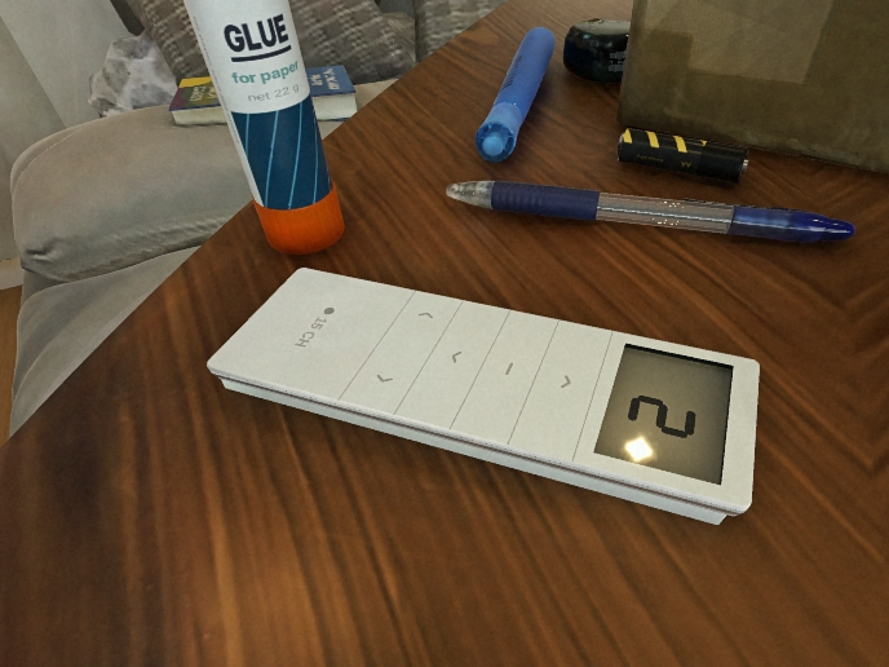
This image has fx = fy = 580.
Of the glue stick and the blue tube at pixel (529, 52), the one farther from the camera is the blue tube.
The actual length of the white remote at pixel (398, 353) is close to 12.8 cm.
The vector from the glue stick at pixel (301, 215) to the white remote at pixel (398, 353) has a length of 7.8 cm.
